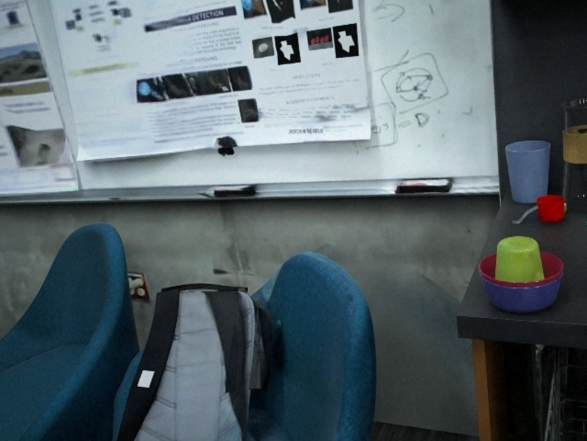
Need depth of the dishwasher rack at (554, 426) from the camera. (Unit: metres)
0.89m

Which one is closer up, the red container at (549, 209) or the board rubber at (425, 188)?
The red container

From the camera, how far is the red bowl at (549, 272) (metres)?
0.96m

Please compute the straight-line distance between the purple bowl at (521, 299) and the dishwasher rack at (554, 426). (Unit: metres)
0.19m

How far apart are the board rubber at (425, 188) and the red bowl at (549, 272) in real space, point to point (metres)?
0.69m

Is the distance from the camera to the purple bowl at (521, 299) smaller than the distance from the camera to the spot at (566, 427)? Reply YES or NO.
YES

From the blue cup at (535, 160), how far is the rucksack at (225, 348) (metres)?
0.78m

